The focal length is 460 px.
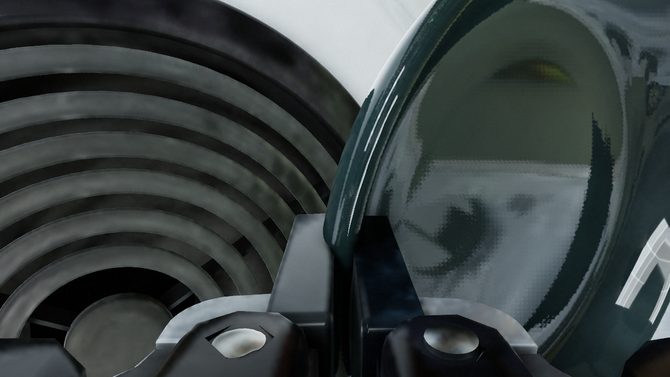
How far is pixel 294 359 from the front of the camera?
3.7 centimetres

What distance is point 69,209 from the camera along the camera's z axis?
169mm

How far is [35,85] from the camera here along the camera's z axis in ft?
0.463

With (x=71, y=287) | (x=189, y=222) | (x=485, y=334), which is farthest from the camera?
(x=71, y=287)

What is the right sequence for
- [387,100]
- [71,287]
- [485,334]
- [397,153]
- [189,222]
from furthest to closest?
[71,287]
[189,222]
[397,153]
[387,100]
[485,334]

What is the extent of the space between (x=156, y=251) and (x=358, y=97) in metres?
0.094

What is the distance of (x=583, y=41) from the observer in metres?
0.114

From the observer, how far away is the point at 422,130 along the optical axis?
0.304ft

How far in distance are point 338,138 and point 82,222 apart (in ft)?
0.297

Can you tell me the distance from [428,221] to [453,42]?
3.7cm

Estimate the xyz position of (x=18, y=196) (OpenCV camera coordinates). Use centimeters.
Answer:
(-8.6, 0.2, 12.5)

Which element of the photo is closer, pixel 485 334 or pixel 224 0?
pixel 485 334

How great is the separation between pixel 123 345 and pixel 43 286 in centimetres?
3.1

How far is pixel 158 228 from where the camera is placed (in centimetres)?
14.4

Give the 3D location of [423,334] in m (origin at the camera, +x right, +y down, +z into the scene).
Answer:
(0.008, 0.013, 0.042)

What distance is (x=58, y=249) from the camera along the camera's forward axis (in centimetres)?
17.0

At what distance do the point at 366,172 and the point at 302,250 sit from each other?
0.015 meters

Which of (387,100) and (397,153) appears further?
(397,153)

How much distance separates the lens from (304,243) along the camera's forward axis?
69 millimetres

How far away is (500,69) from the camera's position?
0.332 feet

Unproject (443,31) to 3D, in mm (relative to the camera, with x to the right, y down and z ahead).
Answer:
(16, -23, 67)

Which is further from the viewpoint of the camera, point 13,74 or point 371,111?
point 13,74

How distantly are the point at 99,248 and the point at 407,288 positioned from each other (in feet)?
0.373
